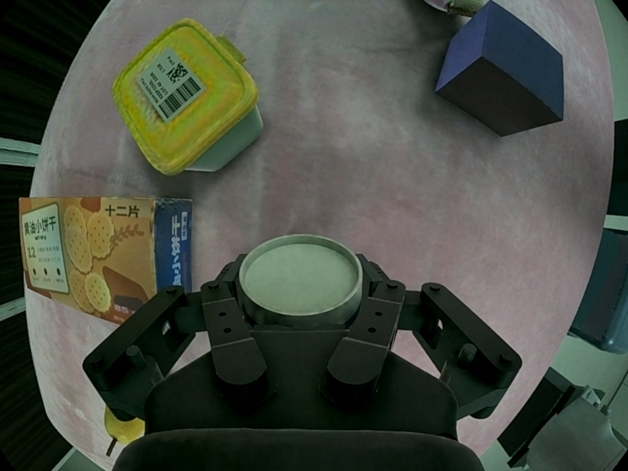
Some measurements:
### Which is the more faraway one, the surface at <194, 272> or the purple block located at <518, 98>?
Between the purple block located at <518, 98> and the surface at <194, 272>, the one that lies farther from the camera is the surface at <194, 272>.

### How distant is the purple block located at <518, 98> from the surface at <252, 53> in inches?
The surface at <252, 53> and the purple block located at <518, 98> are 8.0 inches apart.

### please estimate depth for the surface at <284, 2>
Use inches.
The surface at <284, 2> appears at a camera distance of 6.6 inches.

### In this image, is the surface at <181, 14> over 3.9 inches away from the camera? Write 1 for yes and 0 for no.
1

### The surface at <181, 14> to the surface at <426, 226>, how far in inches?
Going straight from the surface at <181, 14> to the surface at <426, 226> covers 11.9 inches.

